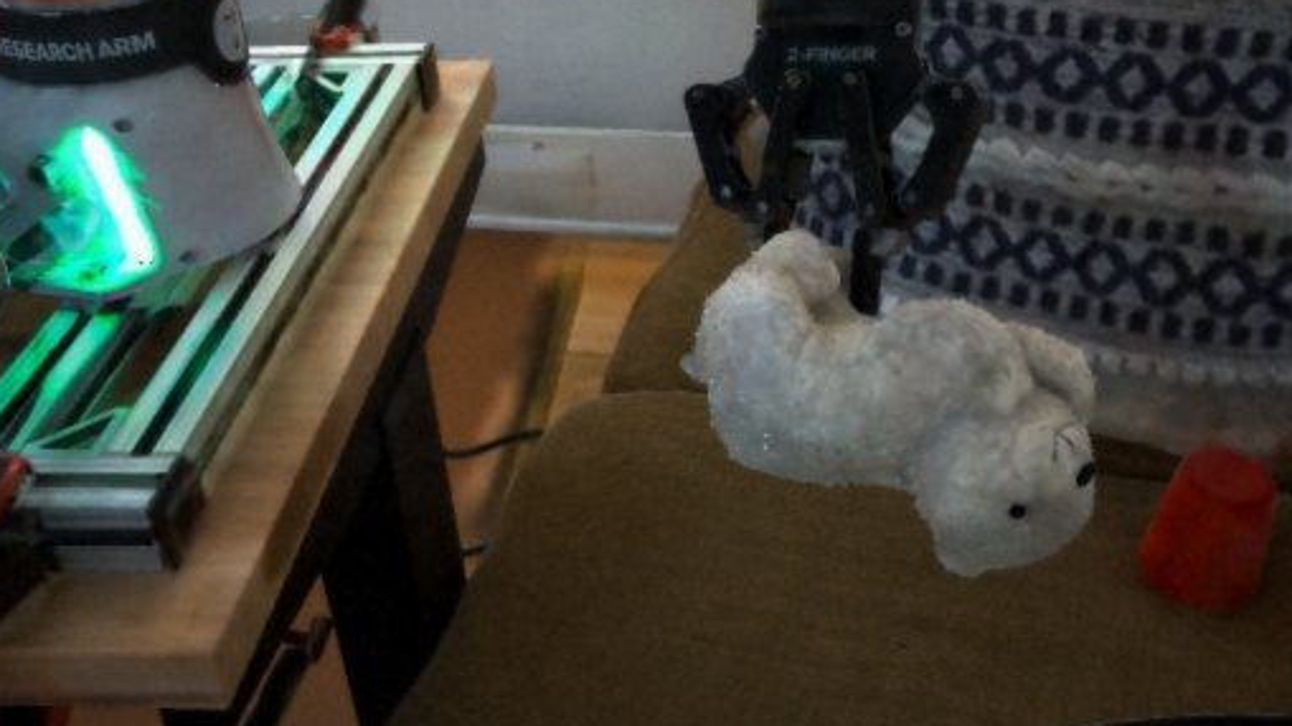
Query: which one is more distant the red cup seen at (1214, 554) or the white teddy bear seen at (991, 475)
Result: It would be the red cup.
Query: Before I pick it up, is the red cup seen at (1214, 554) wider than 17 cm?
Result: no
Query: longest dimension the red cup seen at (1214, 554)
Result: Approximately 10.3 cm.
